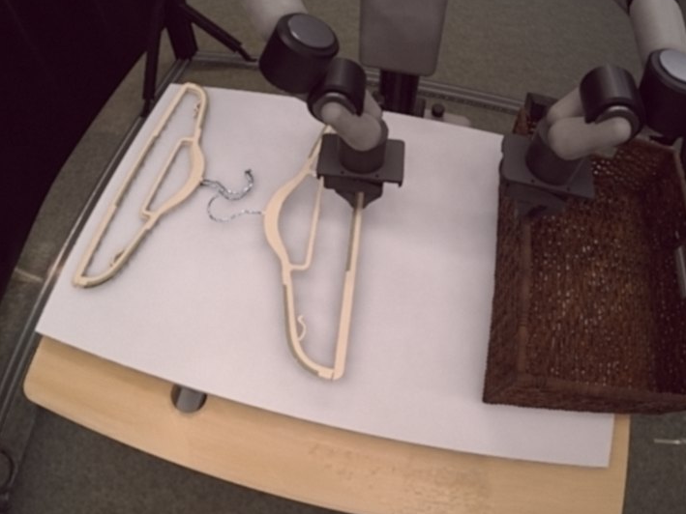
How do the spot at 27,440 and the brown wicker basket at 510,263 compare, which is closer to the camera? the brown wicker basket at 510,263
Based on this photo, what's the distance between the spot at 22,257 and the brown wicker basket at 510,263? 1.526 m
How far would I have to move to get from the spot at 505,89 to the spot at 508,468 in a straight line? 1.600 m
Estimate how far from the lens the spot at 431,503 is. 0.489 m
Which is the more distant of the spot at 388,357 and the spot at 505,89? the spot at 505,89
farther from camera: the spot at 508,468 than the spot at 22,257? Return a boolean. false
